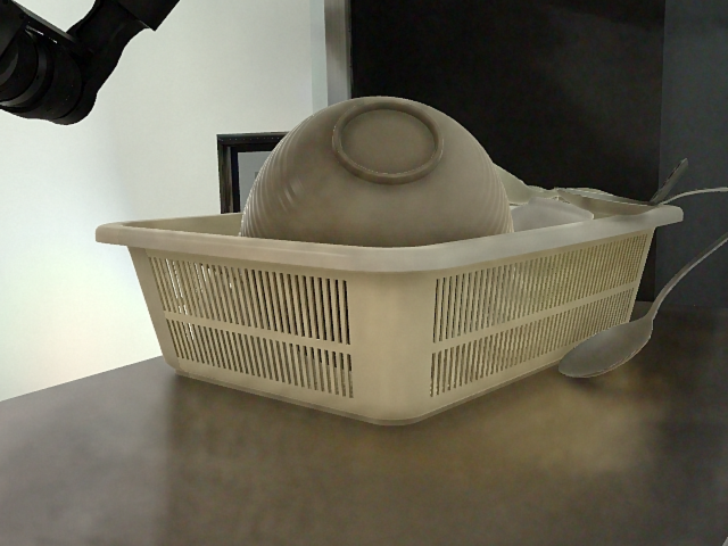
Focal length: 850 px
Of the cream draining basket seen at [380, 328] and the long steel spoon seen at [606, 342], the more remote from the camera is the long steel spoon.
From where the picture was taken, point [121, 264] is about 2.21 meters away.
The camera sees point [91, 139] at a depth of 2.21 meters.
